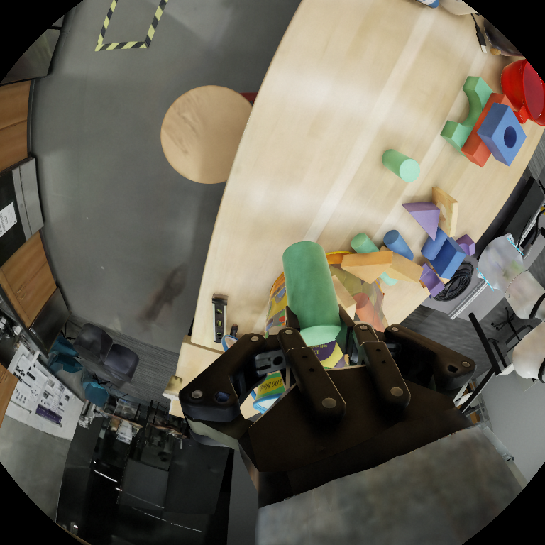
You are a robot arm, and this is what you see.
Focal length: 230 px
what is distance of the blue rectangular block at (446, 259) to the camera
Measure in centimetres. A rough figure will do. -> about 39 cm
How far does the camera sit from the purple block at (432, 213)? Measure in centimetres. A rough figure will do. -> about 35 cm
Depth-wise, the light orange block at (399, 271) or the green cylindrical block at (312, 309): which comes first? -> the green cylindrical block
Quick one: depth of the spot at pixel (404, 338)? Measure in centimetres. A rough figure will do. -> about 11 cm
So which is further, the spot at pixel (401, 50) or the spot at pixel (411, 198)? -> the spot at pixel (411, 198)
